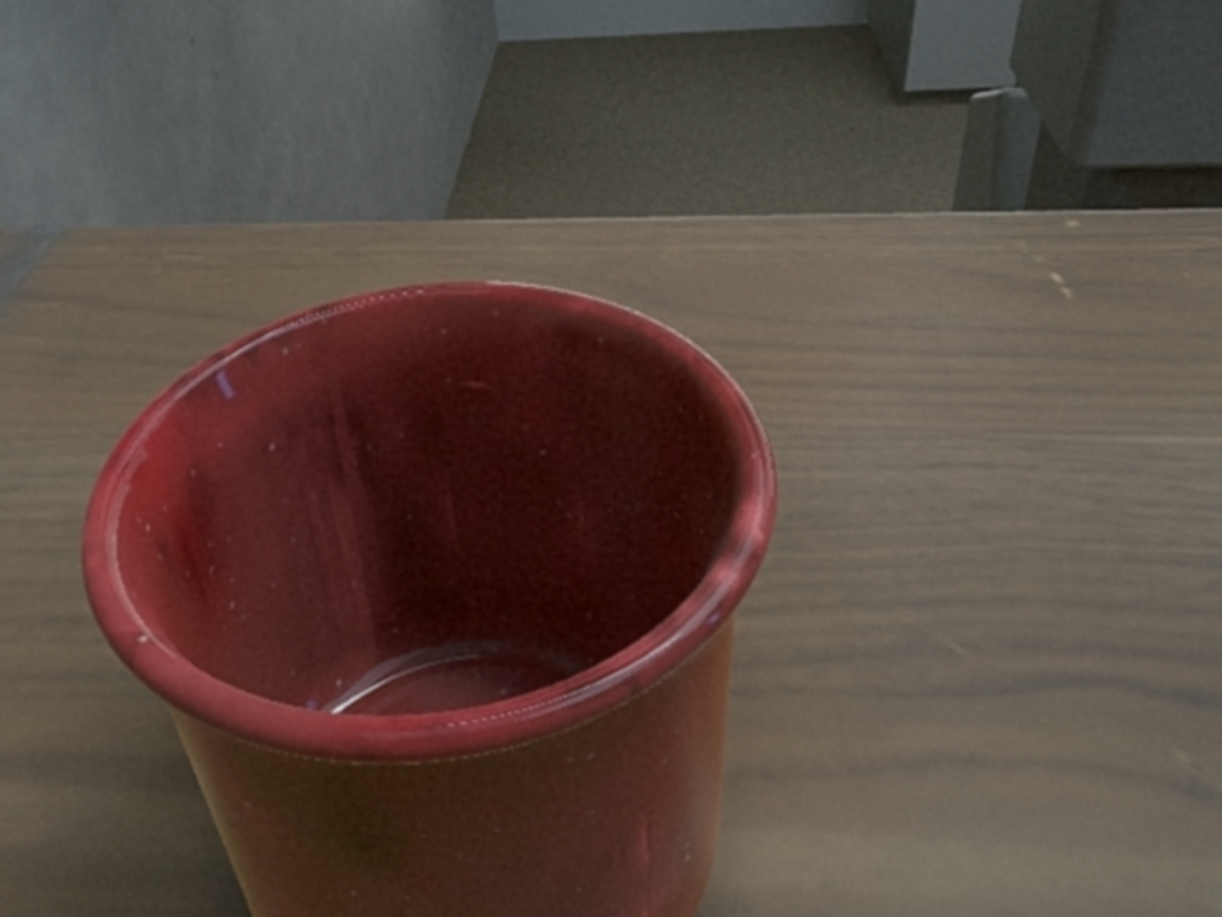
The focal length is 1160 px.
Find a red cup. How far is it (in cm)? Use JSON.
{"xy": [306, 556], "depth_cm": 20.1}
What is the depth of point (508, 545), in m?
0.214
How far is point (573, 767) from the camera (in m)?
0.131
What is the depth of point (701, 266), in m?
0.341
